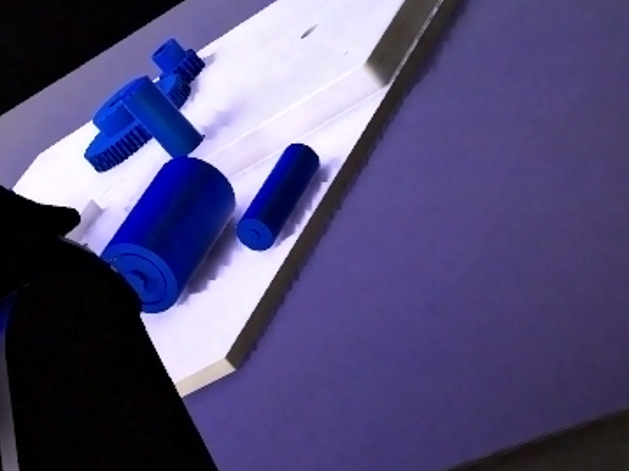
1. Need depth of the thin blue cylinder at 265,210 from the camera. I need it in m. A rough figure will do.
0.84m
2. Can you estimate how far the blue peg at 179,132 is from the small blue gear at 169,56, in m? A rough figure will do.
0.19m
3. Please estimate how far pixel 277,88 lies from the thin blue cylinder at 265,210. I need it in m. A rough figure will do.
0.13m
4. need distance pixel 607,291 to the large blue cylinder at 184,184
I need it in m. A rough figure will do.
0.30m
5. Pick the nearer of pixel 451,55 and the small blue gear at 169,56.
Pixel 451,55
